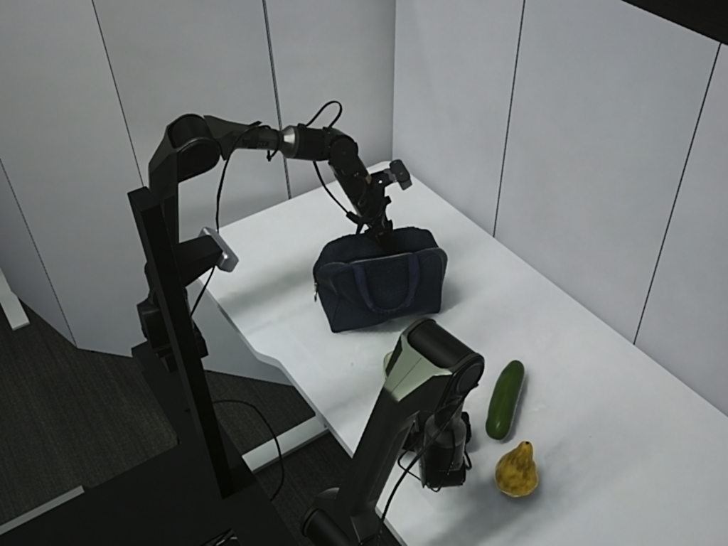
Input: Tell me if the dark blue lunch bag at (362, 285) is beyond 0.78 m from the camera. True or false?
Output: true
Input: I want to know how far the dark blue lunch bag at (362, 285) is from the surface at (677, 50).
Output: 0.64 m
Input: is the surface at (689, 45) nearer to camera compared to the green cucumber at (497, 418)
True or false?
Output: true
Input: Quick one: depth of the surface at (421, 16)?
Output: 1.68 m
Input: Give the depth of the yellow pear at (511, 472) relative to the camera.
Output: 1.22 m
